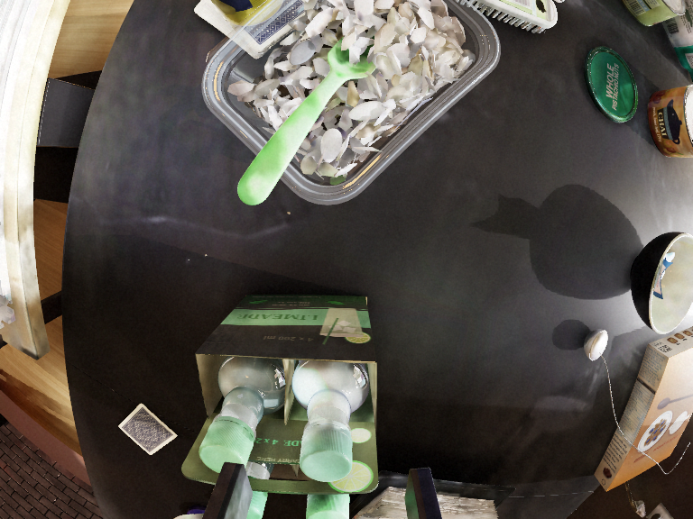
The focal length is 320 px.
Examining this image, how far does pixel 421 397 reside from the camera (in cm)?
31.4

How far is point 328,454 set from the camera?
0.127 m

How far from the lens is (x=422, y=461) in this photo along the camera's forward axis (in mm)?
339

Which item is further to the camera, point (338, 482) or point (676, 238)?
point (676, 238)

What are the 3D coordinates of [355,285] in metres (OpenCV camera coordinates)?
(0.008, 0.023, 0.283)

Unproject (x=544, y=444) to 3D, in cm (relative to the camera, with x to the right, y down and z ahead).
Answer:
(27.8, 26.1, 34.1)

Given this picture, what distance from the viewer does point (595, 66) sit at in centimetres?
22.3

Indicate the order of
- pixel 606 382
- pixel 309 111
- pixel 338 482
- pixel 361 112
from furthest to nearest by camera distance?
1. pixel 606 382
2. pixel 361 112
3. pixel 309 111
4. pixel 338 482

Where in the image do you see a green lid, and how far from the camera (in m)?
(618, 88), 0.227 m

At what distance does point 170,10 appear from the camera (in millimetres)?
218

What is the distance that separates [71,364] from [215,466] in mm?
363

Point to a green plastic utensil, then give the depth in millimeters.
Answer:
(258, 181), 185 millimeters

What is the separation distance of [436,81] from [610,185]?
0.229 meters

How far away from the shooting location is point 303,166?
212 mm

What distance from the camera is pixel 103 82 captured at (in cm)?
23.3

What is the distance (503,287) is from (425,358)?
0.338ft

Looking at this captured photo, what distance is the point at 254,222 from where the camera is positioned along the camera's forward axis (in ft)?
0.886

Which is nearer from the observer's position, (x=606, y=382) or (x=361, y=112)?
(x=361, y=112)

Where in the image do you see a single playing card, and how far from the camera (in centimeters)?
[149,435], 33.4 centimeters

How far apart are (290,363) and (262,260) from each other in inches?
4.40
